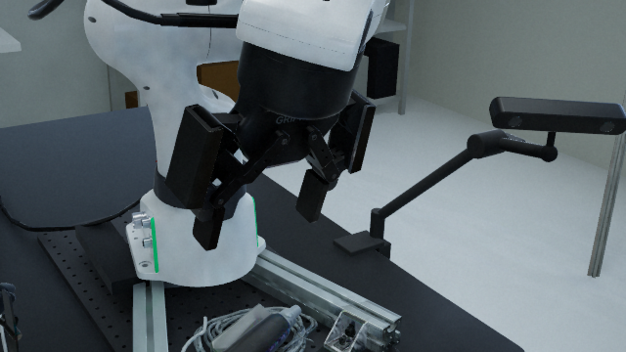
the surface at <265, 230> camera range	123cm
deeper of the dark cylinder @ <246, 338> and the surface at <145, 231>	the surface at <145, 231>
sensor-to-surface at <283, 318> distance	88cm
